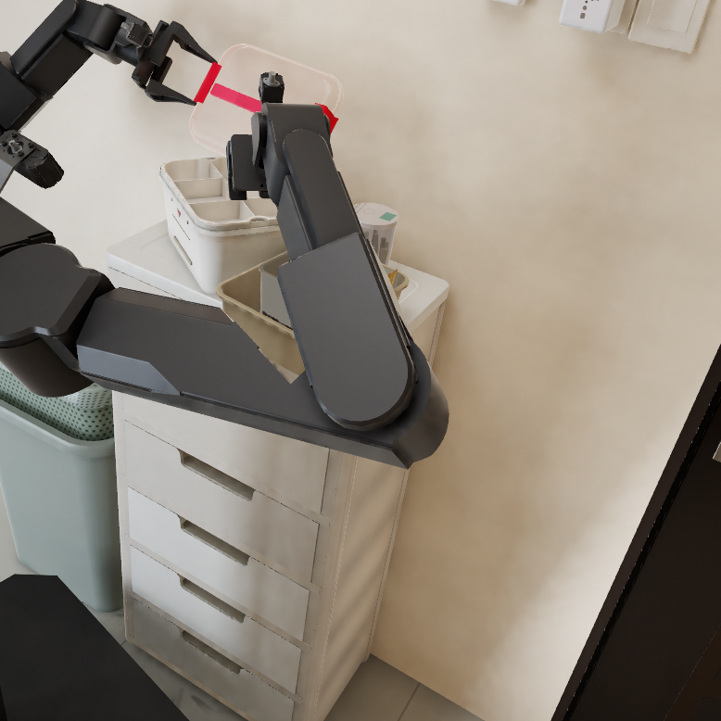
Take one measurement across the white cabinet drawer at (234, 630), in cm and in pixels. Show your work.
Physical span ≈ 41.4 cm
Edges: (131, 565), (298, 671)
Apparent span = √((298 - 131)² + (671 - 565)²) = 198 px
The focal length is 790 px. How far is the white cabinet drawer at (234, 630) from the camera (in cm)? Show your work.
Depth = focal length × physical span / apparent span = 790 × 41.4 / 198 = 165.2 cm
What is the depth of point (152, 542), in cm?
157.3
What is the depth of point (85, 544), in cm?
174.7
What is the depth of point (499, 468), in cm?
143.7
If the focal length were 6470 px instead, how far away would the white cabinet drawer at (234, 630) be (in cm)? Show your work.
Depth = focal length × physical span / apparent span = 6470 × 41.4 / 198 = 1352.8 cm
